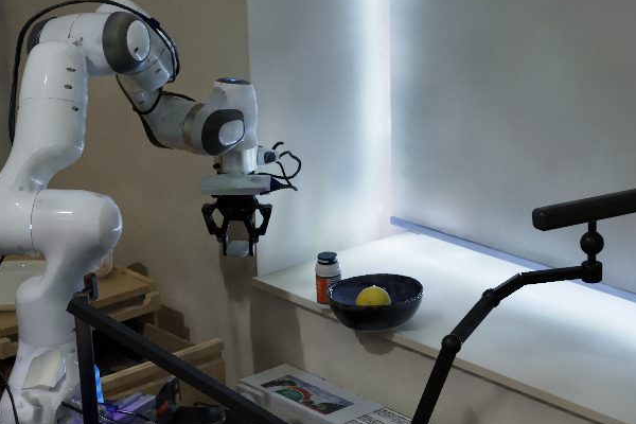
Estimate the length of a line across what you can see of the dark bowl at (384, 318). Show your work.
Actual size: about 17.4 cm
Edge pixels: (328, 302), (420, 302)
Size in pixels = 420 - 328 = 92 px
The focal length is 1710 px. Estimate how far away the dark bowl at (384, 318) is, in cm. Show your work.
Depth = focal length * actual size / size in pixels = 1710 * 17.4 / 92 = 323.4 cm
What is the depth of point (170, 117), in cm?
321.3
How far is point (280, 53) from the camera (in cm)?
346.0
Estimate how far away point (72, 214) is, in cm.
270.3
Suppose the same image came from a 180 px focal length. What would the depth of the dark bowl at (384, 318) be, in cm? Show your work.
Depth = focal length * actual size / size in pixels = 180 * 17.4 / 92 = 34.0 cm
